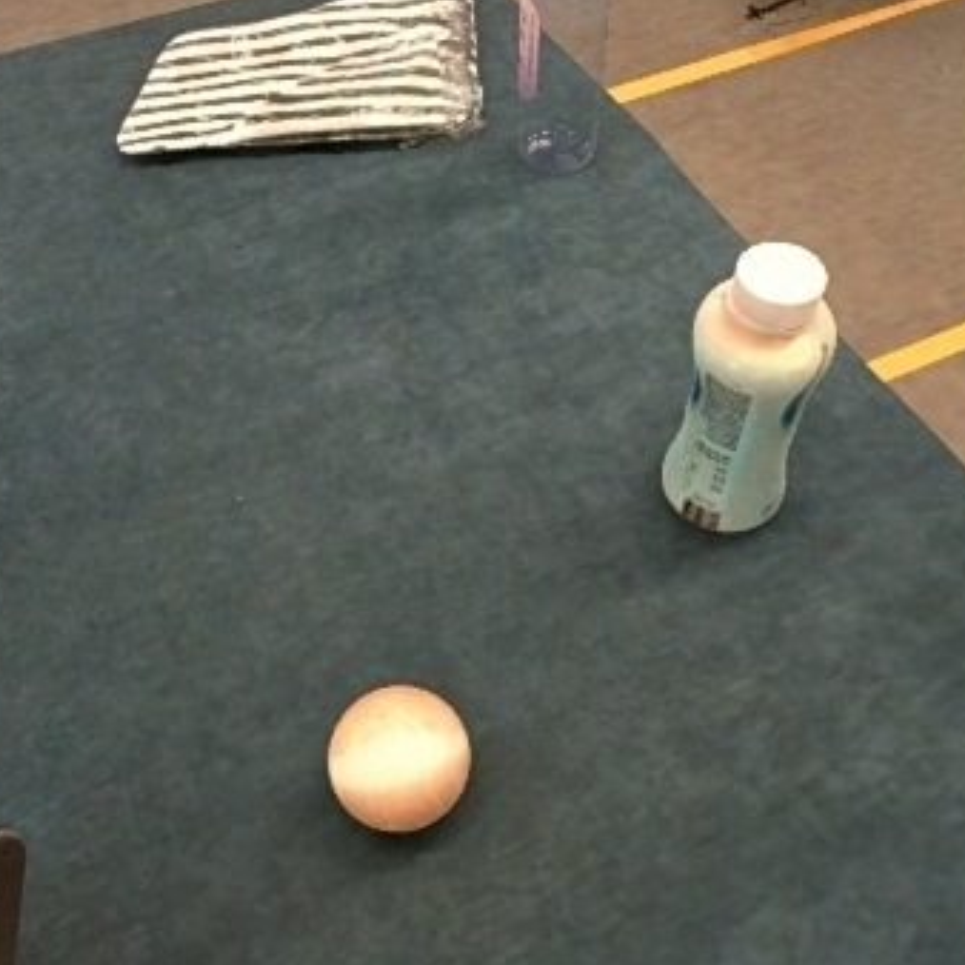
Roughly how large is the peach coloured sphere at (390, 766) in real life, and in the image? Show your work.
Real size ≈ 6.1 cm
Edge pixels: (348, 809), (449, 708)
Apparent size = √((449 − 348)² + (809 − 708)²) = 143 px
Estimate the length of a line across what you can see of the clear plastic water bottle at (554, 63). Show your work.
Real size ≈ 5.8 cm
Edge pixels: (519, 60), (605, 68)
Apparent size = √((605 − 519)² + (68 − 60)²) = 86 px
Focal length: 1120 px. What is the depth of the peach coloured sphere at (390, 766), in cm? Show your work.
Distance = focal length × real size / apparent size = 1120 × 6.1 / 143 = 47.8 cm
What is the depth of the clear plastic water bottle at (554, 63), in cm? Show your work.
Distance = focal length × real size / apparent size = 1120 × 5.8 / 86 = 75.5 cm
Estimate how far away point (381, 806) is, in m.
0.482
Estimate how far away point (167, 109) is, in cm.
82.7
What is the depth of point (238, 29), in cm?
89.2
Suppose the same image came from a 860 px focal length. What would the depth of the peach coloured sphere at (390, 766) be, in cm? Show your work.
Distance = focal length × real size / apparent size = 860 × 6.1 / 143 = 36.7 cm
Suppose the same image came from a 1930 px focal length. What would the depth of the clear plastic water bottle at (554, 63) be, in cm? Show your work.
Distance = focal length × real size / apparent size = 1930 × 5.8 / 86 = 130.2 cm
